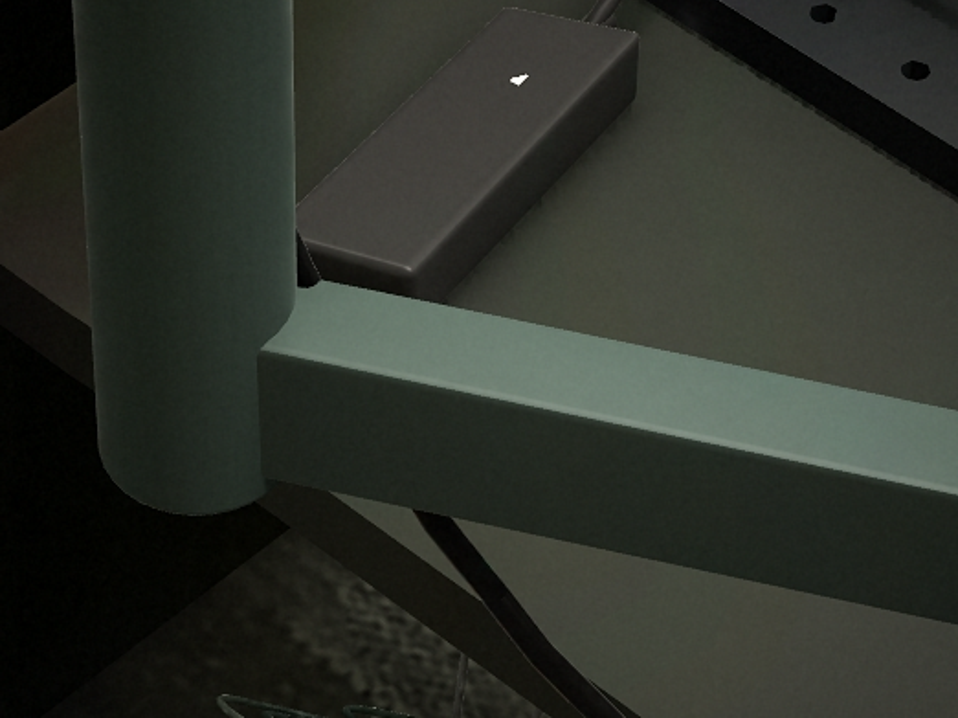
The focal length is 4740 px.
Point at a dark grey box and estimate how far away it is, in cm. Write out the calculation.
Location: (540, 94)
Edge pixels: (414, 91), (531, 209)
Span in pixels = sqrt((531 - 414)**2 + (209 - 91)**2) = 166 px
Actual span ~ 3.4 cm
Depth = focal length * actual span / span in pixels = 4740 * 3.4 / 166 = 97.1 cm
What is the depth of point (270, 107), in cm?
69.2
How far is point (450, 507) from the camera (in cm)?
73.8
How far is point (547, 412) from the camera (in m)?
0.717
